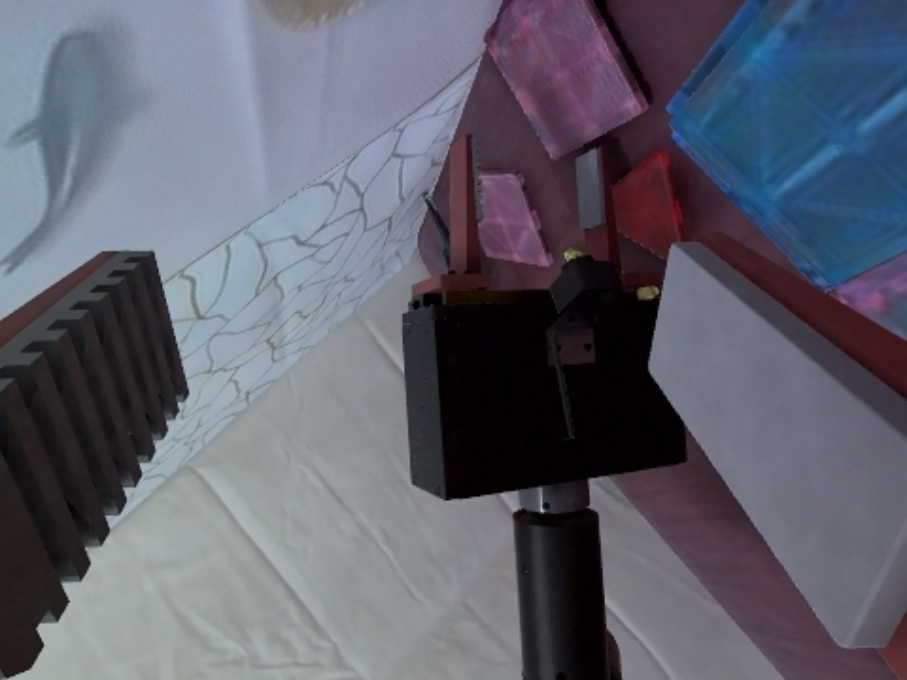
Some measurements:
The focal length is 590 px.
To aim the arm at the pink square tile seen at (541,51), jog it 7 centimetres to the right and 2 centimetres up.
From the end effector fingertips to the spot at pixel (577,271) it is 20 centimetres.
Pointing the fingers straight at the spot at pixel (877,53) calls for a shift of 11 centimetres to the right and 3 centimetres up.
The approach depth from the fingertips to the pink square tile seen at (541,51) is about 28 centimetres.
Ignoring sideways offset, the spot at pixel (877,53) is ahead of the fingertips along the gripper's axis by 9 centimetres.
